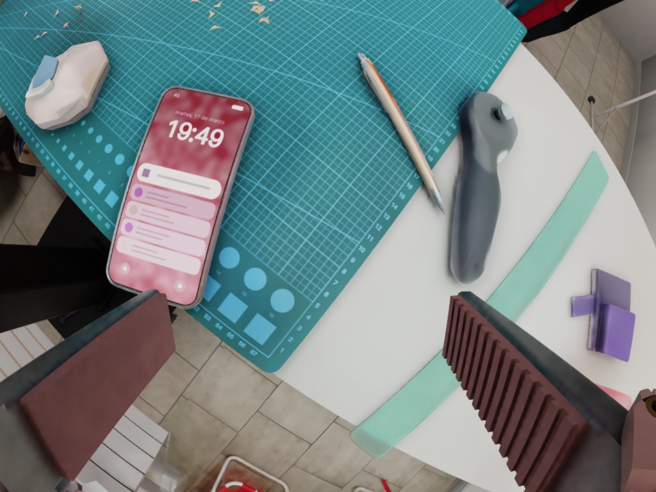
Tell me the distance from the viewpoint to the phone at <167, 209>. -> 194 mm.
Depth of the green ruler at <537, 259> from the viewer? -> 255 mm.
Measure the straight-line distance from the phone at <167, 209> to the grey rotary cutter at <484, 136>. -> 242 mm.
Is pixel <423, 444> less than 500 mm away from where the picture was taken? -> Yes.
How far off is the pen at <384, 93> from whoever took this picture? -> 223 mm.
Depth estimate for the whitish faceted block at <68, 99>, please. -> 164 mm.
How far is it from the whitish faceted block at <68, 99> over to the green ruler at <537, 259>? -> 415 mm.
